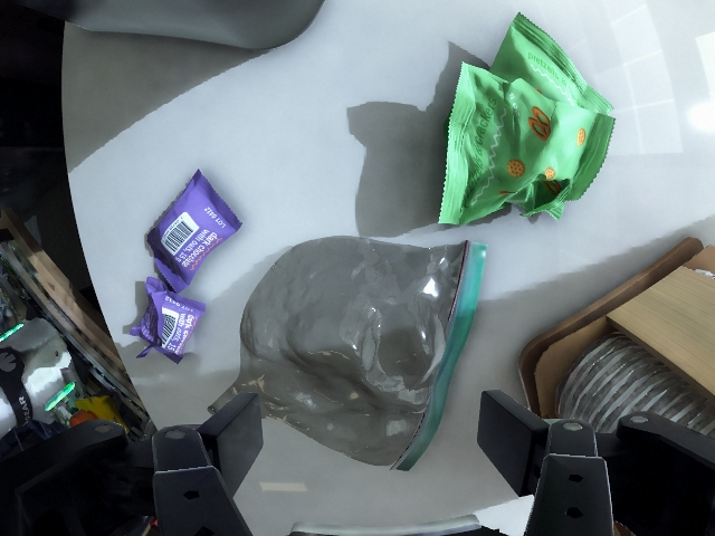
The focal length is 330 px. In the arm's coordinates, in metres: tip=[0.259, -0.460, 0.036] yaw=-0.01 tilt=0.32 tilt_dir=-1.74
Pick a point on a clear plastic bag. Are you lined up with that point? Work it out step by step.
Clear plastic bag: at (310, 325)
Going straight down, the gripper lands at: (372, 331)
Offset right in the image ≈ -0.033 m
Offset up in the image ≈ 0.009 m
Image right, in the arm's axes = (cos(yaw), sin(yaw)) = (cos(-0.01), sin(-0.01)) = (1.000, -0.010)
Image up, in the arm's axes = (-sin(yaw), cos(yaw)) = (0.010, 1.000)
Move = offset right × image right + offset up × image up = -0.033 × (1.000, -0.010) + 0.009 × (0.010, 1.000) = (-0.033, 0.009) m
Target = tip + move = (0.259, -0.460) + (-0.033, 0.009) = (0.226, -0.451) m
Length of the move = √((-0.033)² + 0.009²) = 0.034 m
Lined up (within 0.02 m)? 0.034 ≥ 0.02, so no
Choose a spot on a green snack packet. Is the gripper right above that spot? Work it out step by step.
Green snack packet: at (555, 152)
Going straight down, the gripper lands at: (372, 331)
Offset right in the image ≈ 0.095 m
Offset up in the image ≈ 0.102 m
Image right, in the arm's axes = (cos(yaw), sin(yaw)) = (cos(-0.01), sin(-0.01)) = (1.000, -0.010)
Image up, in the arm's axes = (-sin(yaw), cos(yaw)) = (0.010, 1.000)
Move = offset right × image right + offset up × image up = 0.095 × (1.000, -0.010) + 0.102 × (0.010, 1.000) = (0.096, 0.101) m
Target = tip + move = (0.259, -0.460) + (0.096, 0.101) = (0.355, -0.359) m
Length of the move = √(0.096² + 0.101²) = 0.139 m
Lined up (within 0.02 m)? 0.139 ≥ 0.02, so no
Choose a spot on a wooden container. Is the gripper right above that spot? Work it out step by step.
Wooden container: at (669, 314)
Going straight down, the gripper lands at: (372, 331)
Offset right in the image ≈ 0.194 m
Offset up in the image ≈ 0.016 m
Image right, in the arm's axes = (cos(yaw), sin(yaw)) = (cos(-0.01), sin(-0.01)) = (1.000, -0.010)
Image up, in the arm's axes = (-sin(yaw), cos(yaw)) = (0.010, 1.000)
Move = offset right × image right + offset up × image up = 0.194 × (1.000, -0.010) + 0.016 × (0.010, 1.000) = (0.194, 0.014) m
Target = tip + move = (0.259, -0.460) + (0.194, 0.014) = (0.453, -0.446) m
Length of the move = √(0.194² + 0.014²) = 0.195 m
Lined up (within 0.02 m)? 0.195 ≥ 0.02, so no
